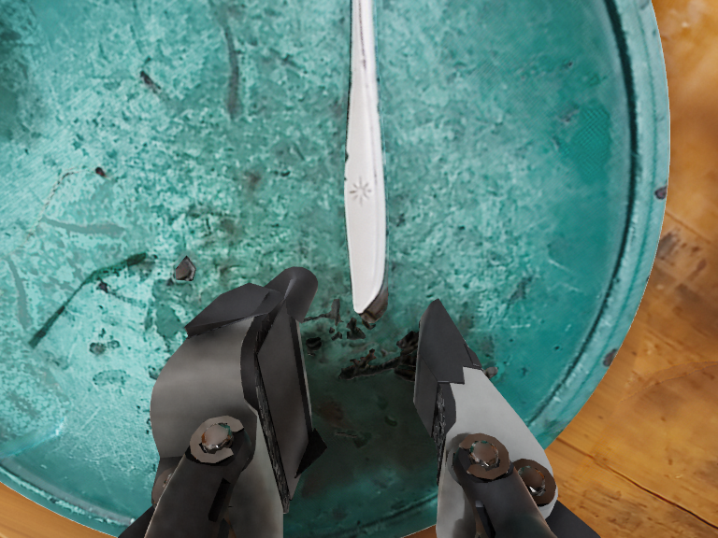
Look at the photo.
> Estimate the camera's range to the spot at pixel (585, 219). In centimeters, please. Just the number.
15.2
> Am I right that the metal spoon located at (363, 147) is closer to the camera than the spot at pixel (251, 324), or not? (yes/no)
No.
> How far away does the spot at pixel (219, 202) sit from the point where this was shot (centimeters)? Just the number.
15.6
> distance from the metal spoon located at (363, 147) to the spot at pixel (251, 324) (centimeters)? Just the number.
8.2
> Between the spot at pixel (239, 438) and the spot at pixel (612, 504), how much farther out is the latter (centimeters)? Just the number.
12.8
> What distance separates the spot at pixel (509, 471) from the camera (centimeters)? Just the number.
7.5
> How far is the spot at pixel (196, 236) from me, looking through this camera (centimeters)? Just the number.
16.0
